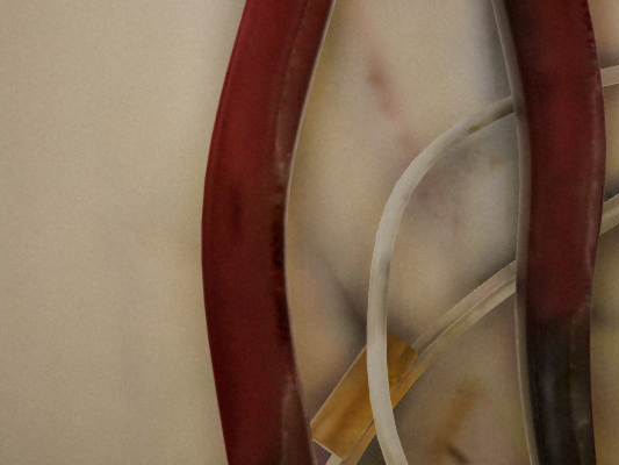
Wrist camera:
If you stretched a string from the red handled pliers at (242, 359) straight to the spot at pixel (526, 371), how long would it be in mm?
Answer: 46 mm
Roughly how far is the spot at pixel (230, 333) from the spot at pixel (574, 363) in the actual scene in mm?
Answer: 54 mm
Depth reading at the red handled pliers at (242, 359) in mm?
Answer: 126 mm
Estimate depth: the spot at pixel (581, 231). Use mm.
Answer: 136 mm
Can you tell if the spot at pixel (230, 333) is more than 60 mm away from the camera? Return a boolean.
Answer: true
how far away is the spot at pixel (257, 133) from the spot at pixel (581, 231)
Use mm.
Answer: 52 mm
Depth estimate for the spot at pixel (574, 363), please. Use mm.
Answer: 138 mm
